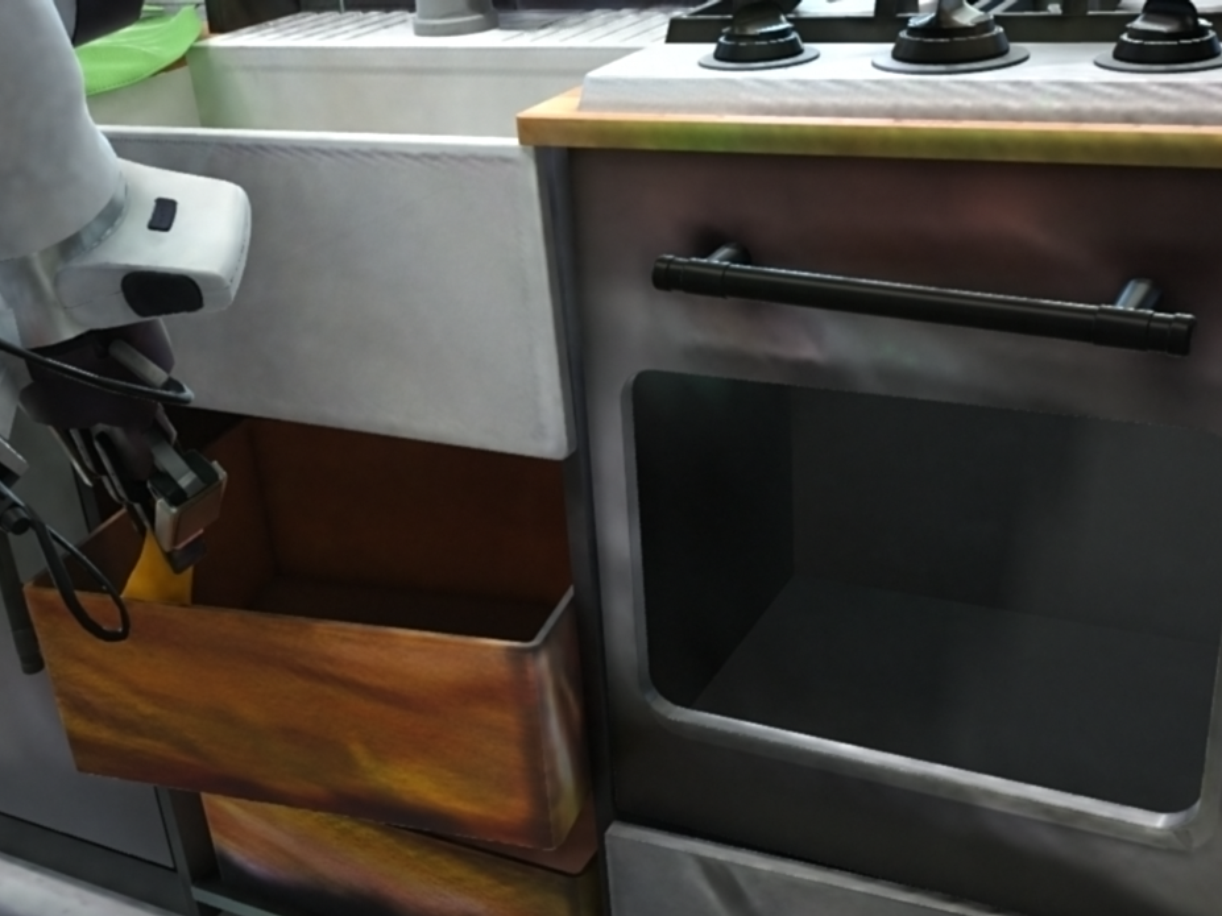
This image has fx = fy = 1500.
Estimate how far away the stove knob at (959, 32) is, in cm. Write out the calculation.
Actual size ≈ 3.9 cm
Opposite edges: (901, 32), (1004, 32)
Size in the image = 1004 − 901 = 103 px
Depth = focal length × actual size ÷ size in the image = 1500 × 3.9 ÷ 103 = 56.8 cm
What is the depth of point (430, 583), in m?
1.009
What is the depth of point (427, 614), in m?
0.985
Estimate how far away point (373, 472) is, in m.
0.984
